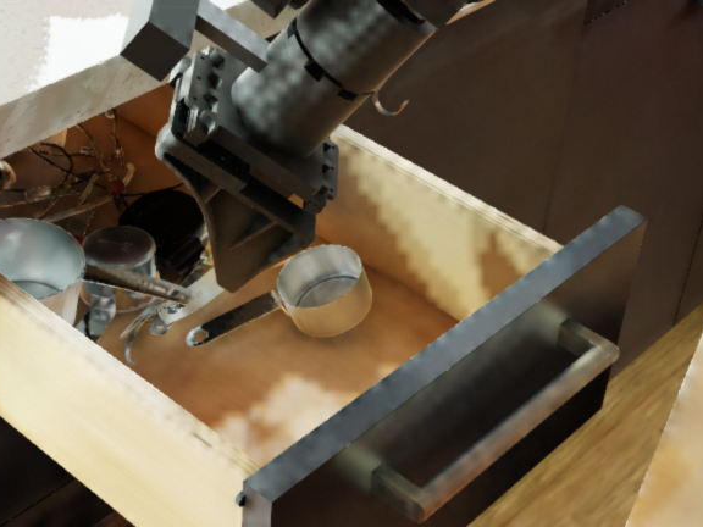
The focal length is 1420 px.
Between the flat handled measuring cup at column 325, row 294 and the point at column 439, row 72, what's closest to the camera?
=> the flat handled measuring cup at column 325, row 294
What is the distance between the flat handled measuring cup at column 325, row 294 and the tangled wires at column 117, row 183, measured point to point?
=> approx. 0.174 m
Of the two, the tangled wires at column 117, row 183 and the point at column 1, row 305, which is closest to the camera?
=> the point at column 1, row 305
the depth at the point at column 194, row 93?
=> approx. 0.746 m
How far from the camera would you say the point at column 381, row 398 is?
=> approx. 0.690 m
